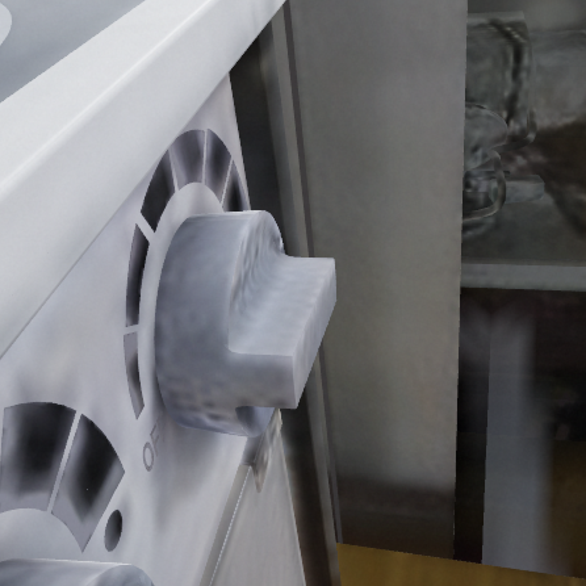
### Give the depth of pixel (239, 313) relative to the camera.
around 11.8 cm

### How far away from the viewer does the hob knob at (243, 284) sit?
around 12.1 cm

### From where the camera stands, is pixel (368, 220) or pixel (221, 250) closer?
pixel (221, 250)

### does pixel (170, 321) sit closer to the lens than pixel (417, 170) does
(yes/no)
yes

